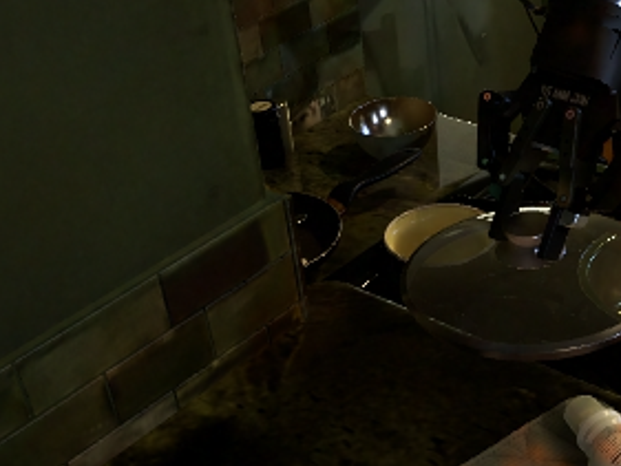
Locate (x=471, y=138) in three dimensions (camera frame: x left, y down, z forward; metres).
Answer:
(-0.229, -0.134, 1.457)

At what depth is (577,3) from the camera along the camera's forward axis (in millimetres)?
674

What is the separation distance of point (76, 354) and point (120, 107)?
168 mm

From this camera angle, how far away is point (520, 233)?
71.7 cm

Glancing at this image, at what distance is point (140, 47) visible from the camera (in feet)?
2.171

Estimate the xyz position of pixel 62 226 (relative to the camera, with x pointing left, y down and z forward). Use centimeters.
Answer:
(15.9, -0.4, 65.8)

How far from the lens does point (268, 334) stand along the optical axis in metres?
0.825

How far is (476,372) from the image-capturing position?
76.6 cm

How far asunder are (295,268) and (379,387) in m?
0.123

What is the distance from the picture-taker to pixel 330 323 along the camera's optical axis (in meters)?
0.841

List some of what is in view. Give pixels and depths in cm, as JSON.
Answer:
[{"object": "small steel bowl", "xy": [398, 118], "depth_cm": 147.3}, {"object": "dark frying pan", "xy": [321, 217], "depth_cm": 128.6}, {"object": "glass lid", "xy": [613, 277], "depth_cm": 70.5}]

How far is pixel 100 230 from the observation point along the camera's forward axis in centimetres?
68.1

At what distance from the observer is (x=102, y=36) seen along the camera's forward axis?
25.16 inches
